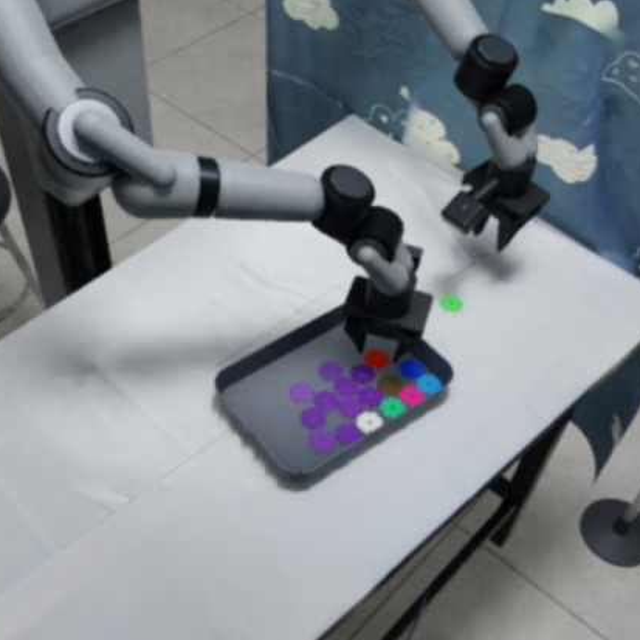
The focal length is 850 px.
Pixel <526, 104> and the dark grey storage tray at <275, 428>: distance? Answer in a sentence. It's about 50.6cm.
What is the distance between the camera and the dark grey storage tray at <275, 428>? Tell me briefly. 104.6cm from the camera.
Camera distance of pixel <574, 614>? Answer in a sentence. The depth is 169.4cm.
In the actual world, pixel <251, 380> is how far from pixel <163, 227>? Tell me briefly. Roughly 138.2cm.
